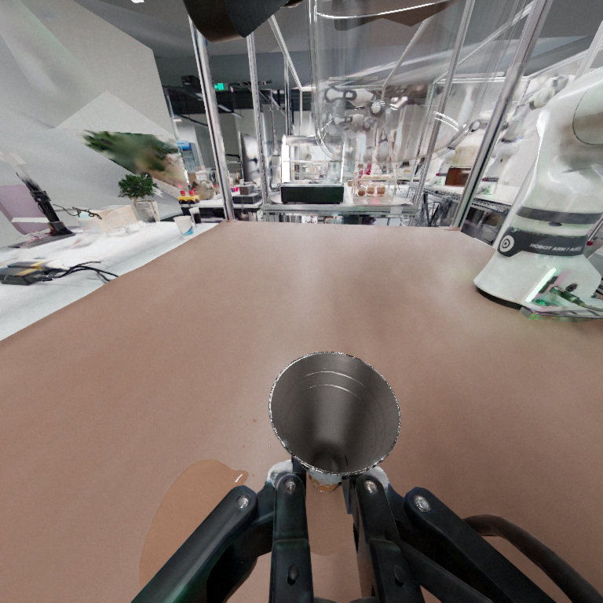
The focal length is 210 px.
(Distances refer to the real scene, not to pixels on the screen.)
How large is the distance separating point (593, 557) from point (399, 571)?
0.886ft

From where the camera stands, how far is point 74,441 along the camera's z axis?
24.3 centimetres

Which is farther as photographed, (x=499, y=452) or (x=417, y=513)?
(x=499, y=452)

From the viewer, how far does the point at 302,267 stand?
65.7 cm

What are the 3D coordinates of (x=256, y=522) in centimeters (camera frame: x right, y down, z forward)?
(-1.7, 8.4, 8.1)

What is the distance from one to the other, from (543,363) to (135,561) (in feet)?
1.827

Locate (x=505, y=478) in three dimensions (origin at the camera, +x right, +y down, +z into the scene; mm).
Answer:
(206, 179, 215)

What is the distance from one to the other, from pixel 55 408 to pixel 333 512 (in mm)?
376

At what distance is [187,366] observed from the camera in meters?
0.334

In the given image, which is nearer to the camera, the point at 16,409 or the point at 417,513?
the point at 417,513

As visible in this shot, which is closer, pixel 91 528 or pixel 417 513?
pixel 417 513

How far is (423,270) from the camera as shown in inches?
25.13

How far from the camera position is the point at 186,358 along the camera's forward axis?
0.348 m

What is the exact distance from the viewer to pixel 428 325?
0.420m

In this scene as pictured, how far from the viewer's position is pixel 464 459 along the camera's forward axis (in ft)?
0.751

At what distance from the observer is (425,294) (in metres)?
0.522

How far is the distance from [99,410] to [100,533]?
140 millimetres
